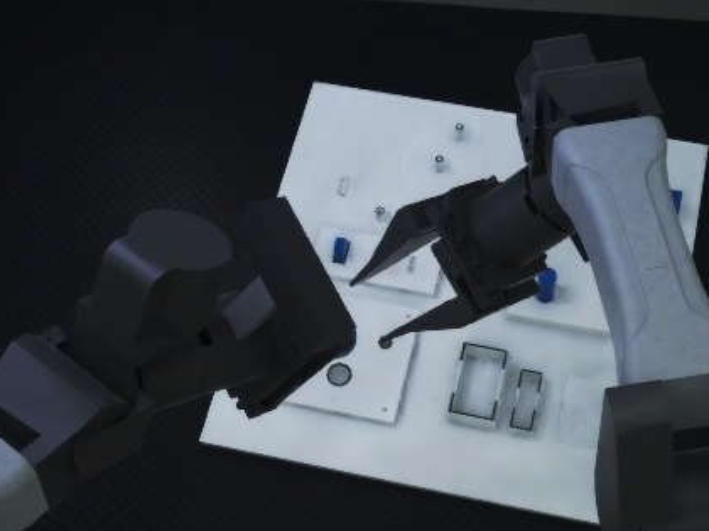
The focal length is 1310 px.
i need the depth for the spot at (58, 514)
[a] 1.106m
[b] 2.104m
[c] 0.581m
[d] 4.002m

[a]

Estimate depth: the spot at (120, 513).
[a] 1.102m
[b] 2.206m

[a]

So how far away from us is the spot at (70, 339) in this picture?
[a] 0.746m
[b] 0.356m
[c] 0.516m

[a]

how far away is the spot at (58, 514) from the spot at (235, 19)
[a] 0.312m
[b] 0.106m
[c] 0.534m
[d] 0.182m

[c]

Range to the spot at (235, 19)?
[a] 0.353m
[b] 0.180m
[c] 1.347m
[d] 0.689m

[c]

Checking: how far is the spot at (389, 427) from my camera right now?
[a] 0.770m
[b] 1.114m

[b]

